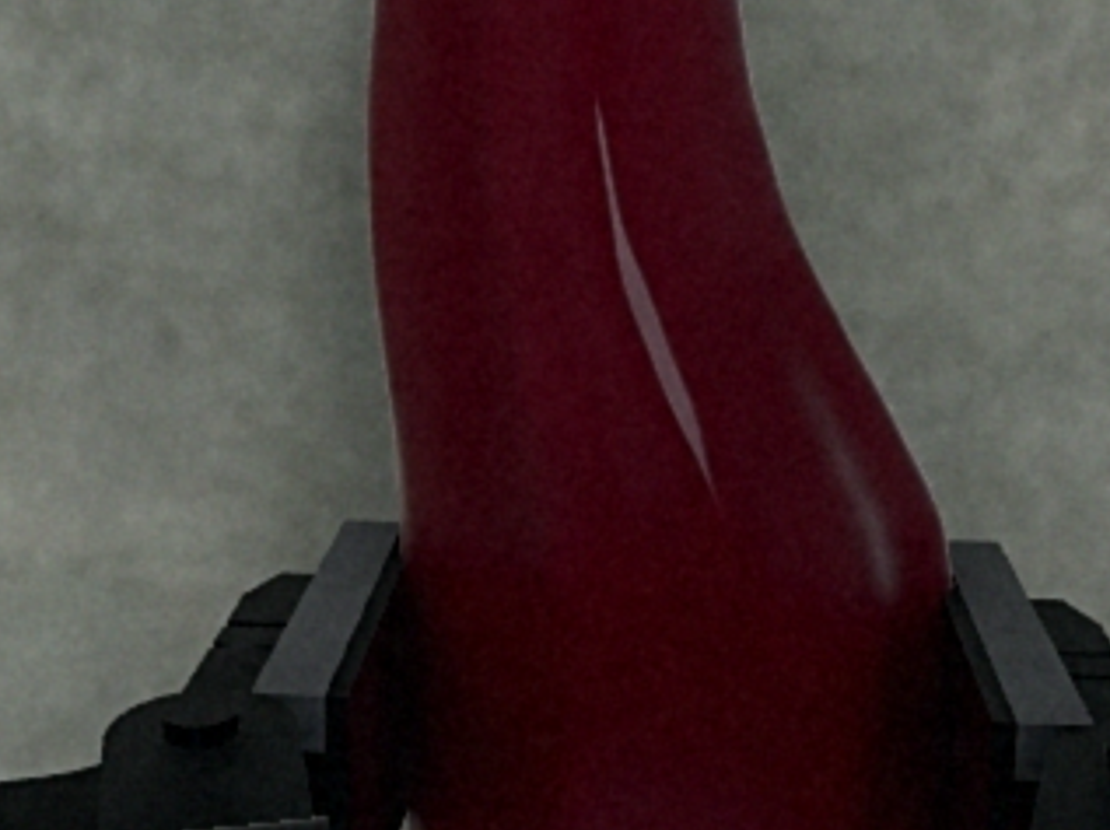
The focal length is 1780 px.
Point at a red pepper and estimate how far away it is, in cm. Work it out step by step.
Pixel: (688, 758)
Endpoints: (383, 364), (854, 345)
Apparent span = sqrt((854 - 383)**2 + (364 - 345)**2) = 471 px
Real span ~ 3.6 cm
Distance from the camera = focal length * real span / apparent span = 1780 * 3.6 / 471 = 13.6 cm
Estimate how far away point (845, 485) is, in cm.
13.0
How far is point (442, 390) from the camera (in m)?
0.134
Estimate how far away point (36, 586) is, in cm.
17.9
